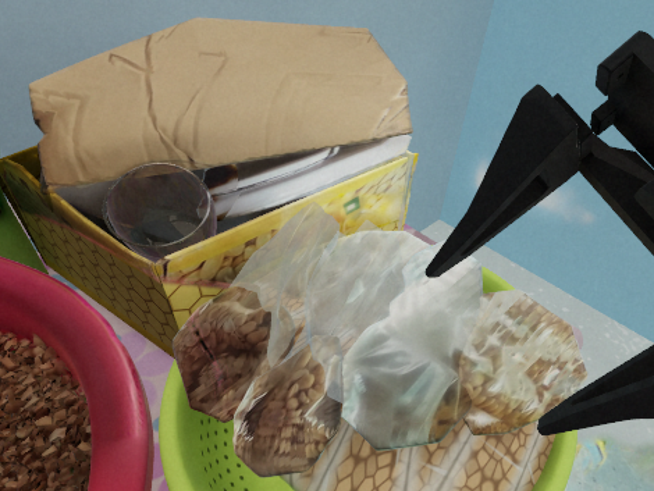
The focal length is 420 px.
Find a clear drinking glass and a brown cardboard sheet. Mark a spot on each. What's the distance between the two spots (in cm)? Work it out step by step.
Clear drinking glass: at (177, 195), depth ~ 41.7 cm
Brown cardboard sheet: at (281, 77), depth ~ 45.6 cm
Offset in the image plane ~ 16.4 cm
Depth offset = 45.6 - 41.7 = 3.9 cm
Straight-line distance = sqrt(offset in the image plane**2 + depth offset**2) = sqrt(16.4**2 + 3.9**2) = 16.9 cm
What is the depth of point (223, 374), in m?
0.30
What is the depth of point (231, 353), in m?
0.31
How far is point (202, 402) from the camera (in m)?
0.28
